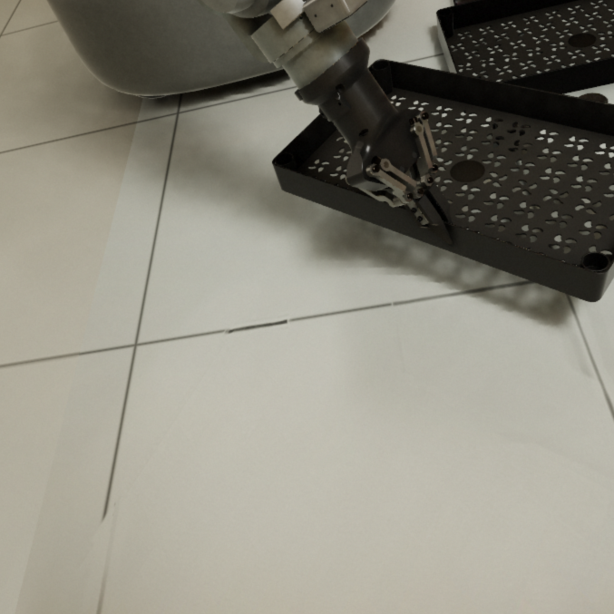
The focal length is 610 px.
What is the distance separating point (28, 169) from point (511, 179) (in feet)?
2.443

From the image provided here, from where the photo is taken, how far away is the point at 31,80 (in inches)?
46.30

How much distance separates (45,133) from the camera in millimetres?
1038

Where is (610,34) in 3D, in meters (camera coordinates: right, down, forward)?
(0.415, -0.371, 0.849)

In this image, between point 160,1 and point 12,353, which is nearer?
point 12,353

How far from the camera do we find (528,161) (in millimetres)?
643

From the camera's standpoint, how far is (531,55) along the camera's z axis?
0.861 m

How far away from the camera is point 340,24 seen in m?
0.491

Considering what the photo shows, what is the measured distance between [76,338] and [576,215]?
0.559 metres

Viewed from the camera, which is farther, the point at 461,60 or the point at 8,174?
the point at 8,174

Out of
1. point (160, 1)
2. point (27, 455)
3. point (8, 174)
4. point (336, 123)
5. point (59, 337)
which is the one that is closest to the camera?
point (336, 123)

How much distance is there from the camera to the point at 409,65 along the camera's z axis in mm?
741

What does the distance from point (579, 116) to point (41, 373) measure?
2.141 feet

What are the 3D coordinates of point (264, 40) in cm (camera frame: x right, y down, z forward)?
(-3.4, -21.0, 48.9)

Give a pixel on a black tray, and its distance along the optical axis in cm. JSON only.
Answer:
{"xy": [594, 277], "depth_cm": 49.8}

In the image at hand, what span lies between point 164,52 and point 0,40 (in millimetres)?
677

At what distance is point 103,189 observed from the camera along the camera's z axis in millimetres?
901

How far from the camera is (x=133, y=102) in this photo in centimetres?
103.5
